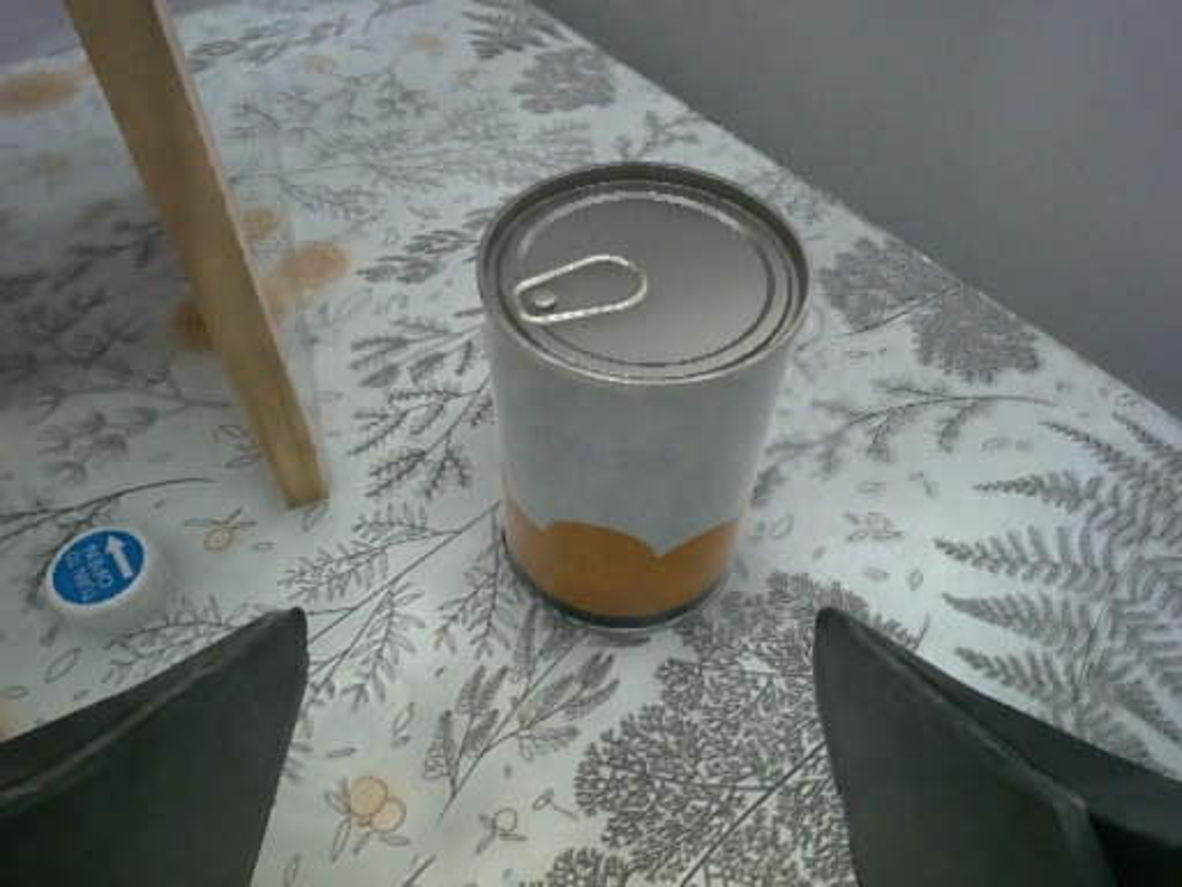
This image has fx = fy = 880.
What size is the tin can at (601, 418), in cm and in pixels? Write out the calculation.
Actual span ≈ 12.9 cm
Edges: (545, 611), (677, 164)
Span in pixels = √((677 − 545)² + (611 − 164)²) = 466 px
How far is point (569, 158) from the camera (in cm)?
41.0
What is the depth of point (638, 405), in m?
0.18
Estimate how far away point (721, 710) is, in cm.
24.8
